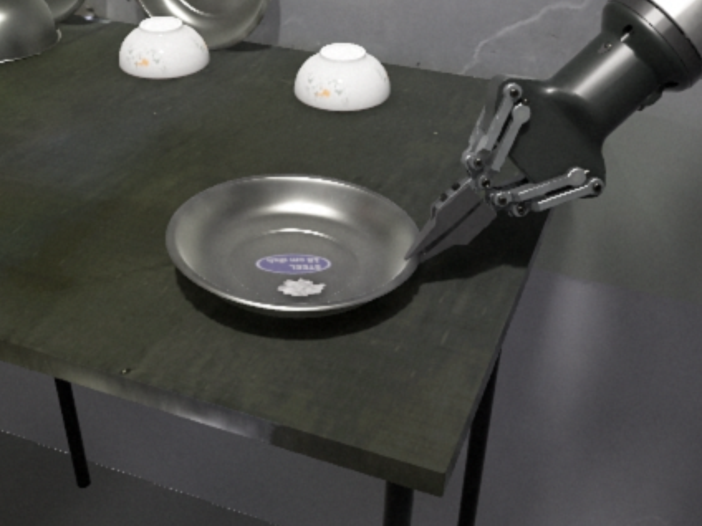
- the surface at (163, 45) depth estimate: 83.4 cm
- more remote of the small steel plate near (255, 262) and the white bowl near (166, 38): The white bowl
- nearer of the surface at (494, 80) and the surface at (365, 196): The surface at (494, 80)
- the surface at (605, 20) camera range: 53.2 cm
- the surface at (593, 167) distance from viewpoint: 54.4 cm
